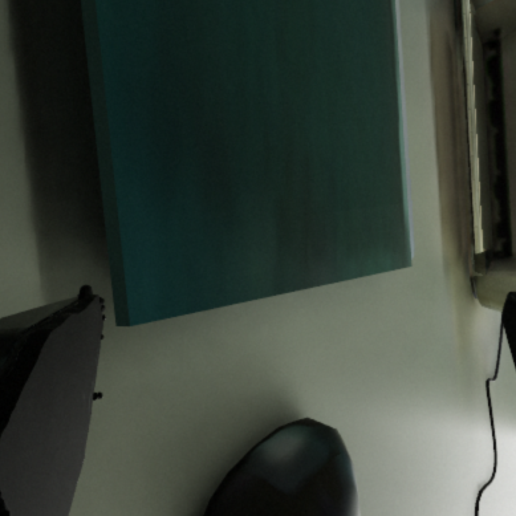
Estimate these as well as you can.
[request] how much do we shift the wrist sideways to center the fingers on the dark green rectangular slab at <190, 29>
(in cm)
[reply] Left: 2.8cm
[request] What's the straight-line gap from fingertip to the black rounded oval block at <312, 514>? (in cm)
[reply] Roughly 11.0cm
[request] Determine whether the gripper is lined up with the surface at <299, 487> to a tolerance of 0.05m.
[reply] Nope
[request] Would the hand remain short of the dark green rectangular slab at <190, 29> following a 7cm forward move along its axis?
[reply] Yep
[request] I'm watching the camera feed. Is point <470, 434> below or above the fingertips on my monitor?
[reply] Below
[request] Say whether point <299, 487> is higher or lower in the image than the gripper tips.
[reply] Lower
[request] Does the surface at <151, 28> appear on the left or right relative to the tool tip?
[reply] Left
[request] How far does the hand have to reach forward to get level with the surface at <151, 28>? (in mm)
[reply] Roughly 69mm
